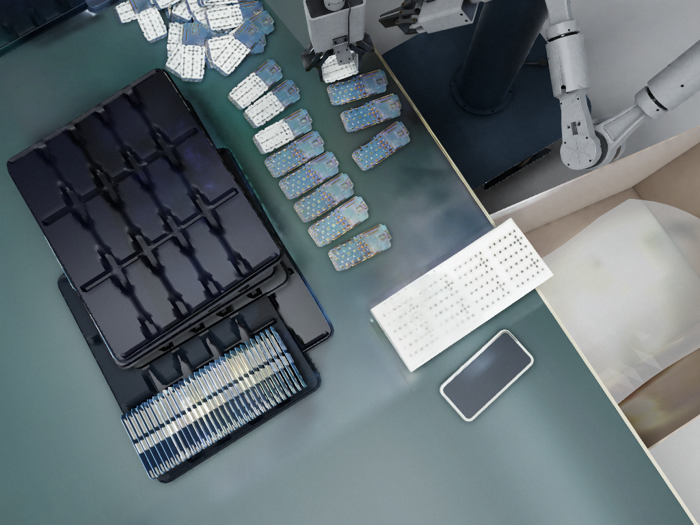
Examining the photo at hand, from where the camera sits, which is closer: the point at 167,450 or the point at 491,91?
the point at 167,450

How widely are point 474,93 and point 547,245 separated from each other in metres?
0.589

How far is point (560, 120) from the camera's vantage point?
1.644m

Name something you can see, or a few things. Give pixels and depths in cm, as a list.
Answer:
- phone (487, 372): 97.4 cm
- empty black tray (186, 219): 94.0 cm

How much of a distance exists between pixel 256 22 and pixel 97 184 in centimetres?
47.4

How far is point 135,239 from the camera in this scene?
941mm

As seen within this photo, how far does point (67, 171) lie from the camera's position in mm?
961

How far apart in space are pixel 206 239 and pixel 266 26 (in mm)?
499

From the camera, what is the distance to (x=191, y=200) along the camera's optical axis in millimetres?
945

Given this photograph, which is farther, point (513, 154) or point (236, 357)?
point (513, 154)

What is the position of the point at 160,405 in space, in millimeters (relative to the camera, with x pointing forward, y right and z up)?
(942, -334, -253)

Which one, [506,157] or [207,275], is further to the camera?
[506,157]

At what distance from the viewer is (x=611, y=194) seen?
1.808m

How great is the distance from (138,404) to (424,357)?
53.0 centimetres

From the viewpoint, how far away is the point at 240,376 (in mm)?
958

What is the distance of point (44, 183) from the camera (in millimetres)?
958

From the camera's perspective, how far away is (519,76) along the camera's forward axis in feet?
5.496

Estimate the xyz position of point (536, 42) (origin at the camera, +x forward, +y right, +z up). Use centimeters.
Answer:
(169.6, 59.2, 69.9)
